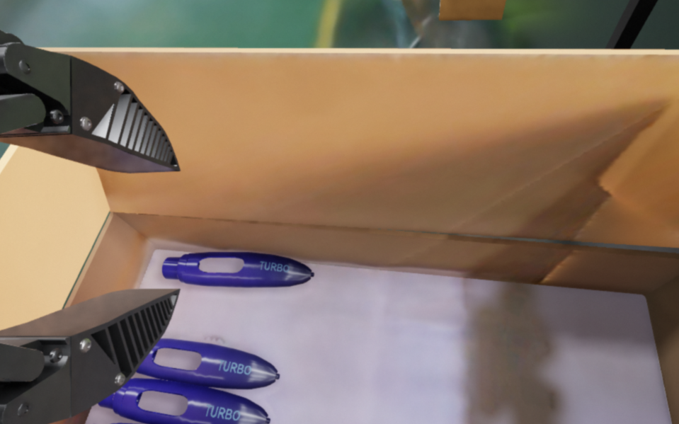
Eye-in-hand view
Q: How far does the blue-purple plastic casing seen at (286, 272) lie from the point of view of this shot? Give it in centimetres. Use a full sentence.
A: The distance between the lens and the blue-purple plastic casing seen at (286, 272) is 42.7 cm.
Q: What's the depth of point (475, 420) in this frame? Give it in centimetres. Use a full sentence.
A: Relative to the camera, point (475, 420) sits at a depth of 35.3 cm.
Q: Identify the one closer to the camera: point (499, 100) or point (468, 346). Use a full sentence.
A: Between point (499, 100) and point (468, 346), the one closer to the camera is point (499, 100).
Q: Distance of point (610, 320) from camera < 30 cm? Return a boolean.
A: False
Q: How far are point (610, 320) and the blue-purple plastic casing seen at (286, 272) from each other? Give it in centimetres. Use a full sentence.
A: The Euclidean distance from point (610, 320) to the blue-purple plastic casing seen at (286, 272) measures 31.4 cm.
